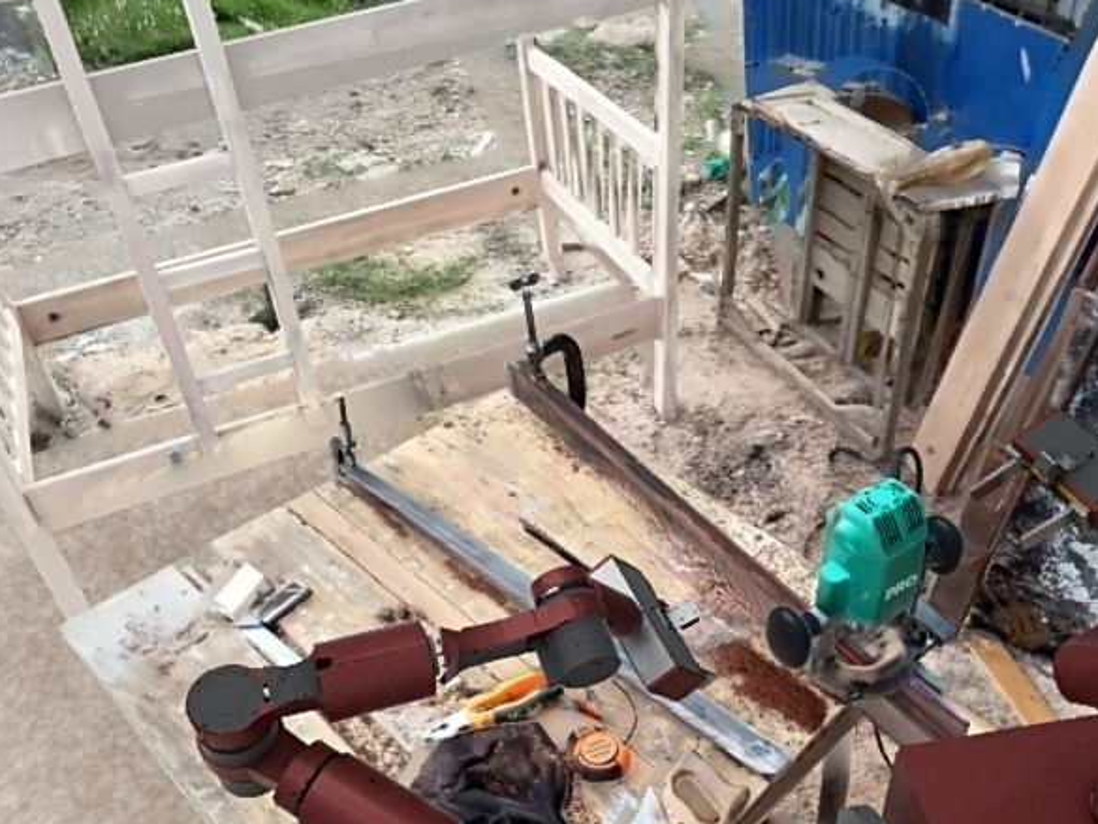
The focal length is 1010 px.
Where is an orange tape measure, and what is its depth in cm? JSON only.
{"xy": [595, 755], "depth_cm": 127.5}
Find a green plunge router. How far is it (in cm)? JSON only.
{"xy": [867, 569], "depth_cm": 115.7}
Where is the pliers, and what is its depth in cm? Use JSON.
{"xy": [497, 715], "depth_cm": 135.0}
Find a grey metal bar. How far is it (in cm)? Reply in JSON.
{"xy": [454, 538], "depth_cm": 159.8}
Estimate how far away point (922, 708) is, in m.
1.27
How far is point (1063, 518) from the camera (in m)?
1.25
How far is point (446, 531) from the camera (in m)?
1.61
